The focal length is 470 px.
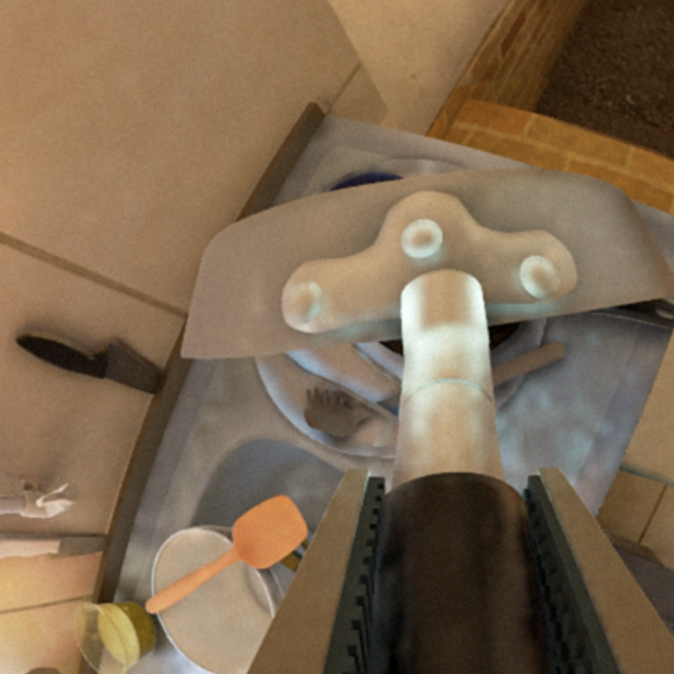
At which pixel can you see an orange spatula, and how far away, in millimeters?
(261,534), 454 millimeters

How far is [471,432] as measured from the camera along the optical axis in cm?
8.5

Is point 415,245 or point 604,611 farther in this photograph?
point 415,245

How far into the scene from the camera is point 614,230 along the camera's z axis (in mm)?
155

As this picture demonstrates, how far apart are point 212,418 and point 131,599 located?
340mm

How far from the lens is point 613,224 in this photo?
157 millimetres

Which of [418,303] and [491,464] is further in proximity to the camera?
[418,303]

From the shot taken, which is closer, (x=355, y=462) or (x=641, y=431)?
(x=355, y=462)

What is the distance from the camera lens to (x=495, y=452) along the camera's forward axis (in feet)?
0.278

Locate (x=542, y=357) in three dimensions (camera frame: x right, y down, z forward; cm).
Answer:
(19.5, 1.9, 41.5)

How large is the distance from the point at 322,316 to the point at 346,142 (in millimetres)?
532

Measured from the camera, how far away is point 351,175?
58.4 centimetres

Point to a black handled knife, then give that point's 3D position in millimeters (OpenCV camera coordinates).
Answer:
(103,366), at (-274, 31, 501)

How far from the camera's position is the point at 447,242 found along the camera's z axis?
0.140 metres

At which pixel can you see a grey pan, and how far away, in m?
[473, 665], 0.044 m

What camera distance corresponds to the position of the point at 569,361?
0.427 meters

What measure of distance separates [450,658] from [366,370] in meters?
0.477

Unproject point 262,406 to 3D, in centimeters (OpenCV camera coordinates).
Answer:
(-9.4, 8.5, 57.4)

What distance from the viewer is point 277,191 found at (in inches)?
24.55

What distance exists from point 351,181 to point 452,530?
1.844ft
